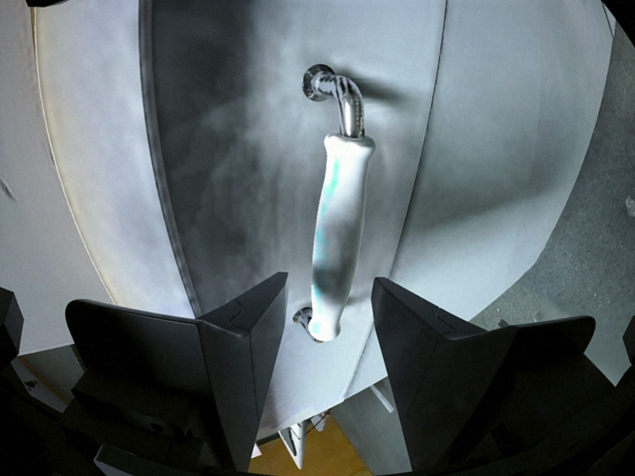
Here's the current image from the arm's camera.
| gripper aim correction toward the spot at pixel 62,317 | 268 mm left, then 89 mm down. |
| gripper aim correction toward the spot at pixel 264,207 | 27 mm left, then 29 mm up. |
| gripper aim correction toward the spot at pixel 46,341 | 317 mm left, then 125 mm down. |
| gripper advance needed to reach the spot at pixel 62,317 | 68 mm. |
| range to the spot at pixel 46,341 | 206 mm. |
| forward gap from the jaw tips along the gripper's axis to the spot at pixel 264,207 | 14 mm. |
